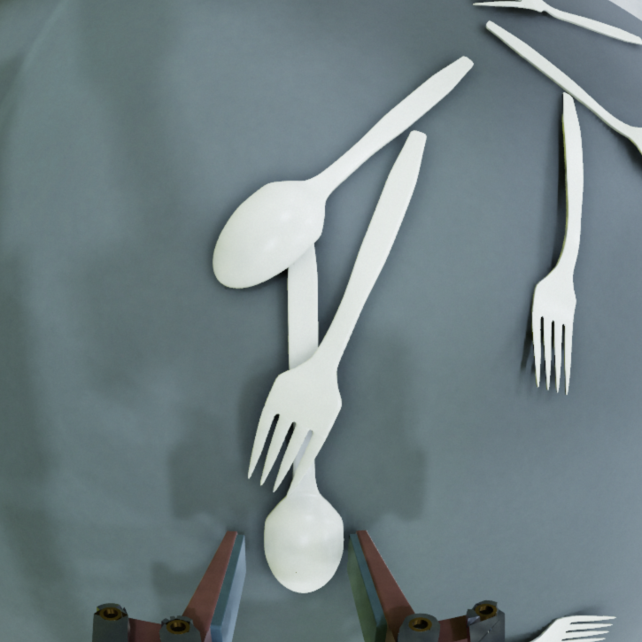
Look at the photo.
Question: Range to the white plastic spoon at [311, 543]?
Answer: Relative to the camera, the white plastic spoon at [311, 543] sits at a depth of 142mm.

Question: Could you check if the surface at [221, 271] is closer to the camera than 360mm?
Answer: yes

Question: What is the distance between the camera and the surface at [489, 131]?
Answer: From where the picture was taken, the surface at [489, 131] is about 168mm away.

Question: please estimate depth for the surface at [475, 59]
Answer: As far as I can tell, the surface at [475, 59] is 170mm from the camera.

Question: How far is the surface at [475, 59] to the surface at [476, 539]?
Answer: The actual distance between the surface at [475, 59] and the surface at [476, 539] is close to 247mm.

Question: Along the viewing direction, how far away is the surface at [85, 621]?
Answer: Measured from the camera, the surface at [85, 621] is 145mm away.

